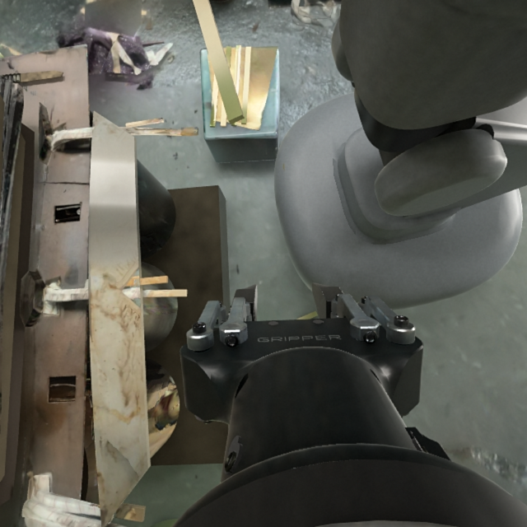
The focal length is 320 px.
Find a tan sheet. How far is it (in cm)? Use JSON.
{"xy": [259, 76], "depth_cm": 91.1}
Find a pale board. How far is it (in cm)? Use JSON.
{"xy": [109, 251], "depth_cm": 43.1}
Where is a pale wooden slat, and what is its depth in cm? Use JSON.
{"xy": [201, 8], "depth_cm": 30.9}
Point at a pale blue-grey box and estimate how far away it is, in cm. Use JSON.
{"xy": [239, 142], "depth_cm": 91.9}
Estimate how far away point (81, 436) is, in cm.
43.6
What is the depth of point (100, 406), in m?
0.402
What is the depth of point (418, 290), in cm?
70.0
